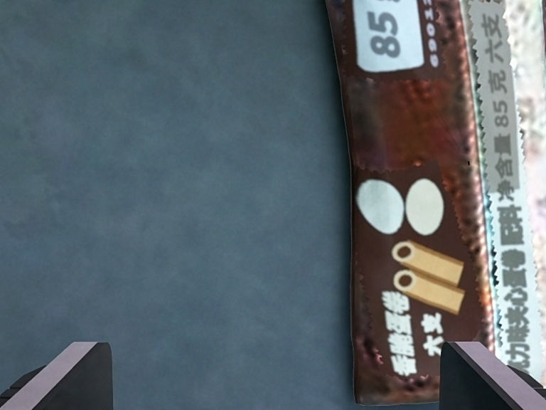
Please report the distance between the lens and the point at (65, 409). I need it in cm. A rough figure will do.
The depth is 9 cm.
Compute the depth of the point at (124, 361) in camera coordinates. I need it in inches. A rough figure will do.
About 10 in.
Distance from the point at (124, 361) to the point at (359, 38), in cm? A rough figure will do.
About 18 cm apart.
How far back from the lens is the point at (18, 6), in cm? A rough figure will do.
About 24 cm from the camera.
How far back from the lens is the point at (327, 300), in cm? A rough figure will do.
The point at (327, 300) sits about 25 cm away.
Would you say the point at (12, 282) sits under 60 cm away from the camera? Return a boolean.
true
